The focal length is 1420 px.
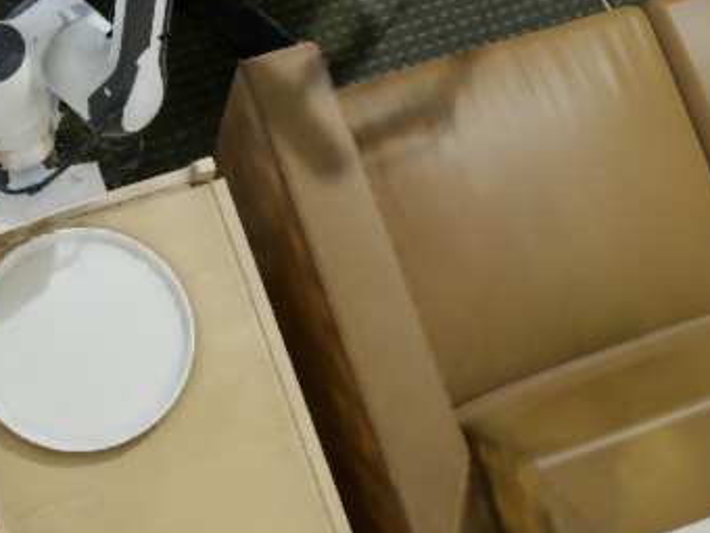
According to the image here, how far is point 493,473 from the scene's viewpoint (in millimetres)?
1702

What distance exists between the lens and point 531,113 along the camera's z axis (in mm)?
2121

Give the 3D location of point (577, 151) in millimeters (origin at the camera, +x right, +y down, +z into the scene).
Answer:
(324, -168, 2118)

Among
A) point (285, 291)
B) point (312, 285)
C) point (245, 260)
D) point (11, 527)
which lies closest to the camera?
point (11, 527)

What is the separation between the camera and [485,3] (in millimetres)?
2672

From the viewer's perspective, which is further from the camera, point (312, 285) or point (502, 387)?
point (502, 387)

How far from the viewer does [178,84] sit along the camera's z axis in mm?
2531

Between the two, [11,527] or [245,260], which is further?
[245,260]

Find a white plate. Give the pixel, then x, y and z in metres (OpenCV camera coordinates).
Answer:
(57, 358), at (-0.347, 0.107, 1.640)

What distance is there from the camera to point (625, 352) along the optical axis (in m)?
1.861

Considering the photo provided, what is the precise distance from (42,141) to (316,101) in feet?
1.345

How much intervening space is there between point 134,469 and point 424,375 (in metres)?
0.378

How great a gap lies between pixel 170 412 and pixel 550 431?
0.439 m

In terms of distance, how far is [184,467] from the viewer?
1.644m

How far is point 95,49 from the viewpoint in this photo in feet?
4.816

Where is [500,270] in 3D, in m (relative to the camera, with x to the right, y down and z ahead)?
(0.206, 0.006, 2.060)

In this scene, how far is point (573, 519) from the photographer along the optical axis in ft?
5.198

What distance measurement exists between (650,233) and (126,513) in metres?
0.913
